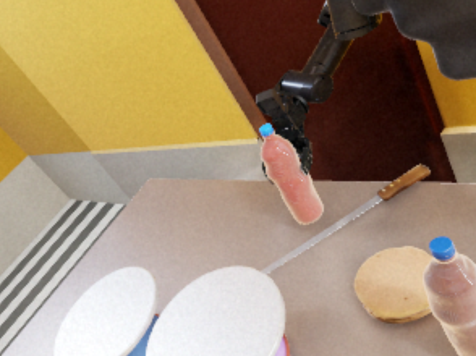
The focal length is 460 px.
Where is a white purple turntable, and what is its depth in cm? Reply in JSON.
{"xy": [216, 313], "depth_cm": 93.1}
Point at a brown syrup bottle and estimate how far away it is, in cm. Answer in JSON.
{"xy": [460, 293], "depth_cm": 59.0}
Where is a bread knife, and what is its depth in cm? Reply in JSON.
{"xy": [394, 186], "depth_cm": 108.1}
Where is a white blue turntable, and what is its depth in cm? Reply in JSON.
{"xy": [119, 309], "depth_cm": 111.8}
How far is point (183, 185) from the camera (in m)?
1.682
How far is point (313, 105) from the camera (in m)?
1.939
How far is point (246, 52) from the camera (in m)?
1.924
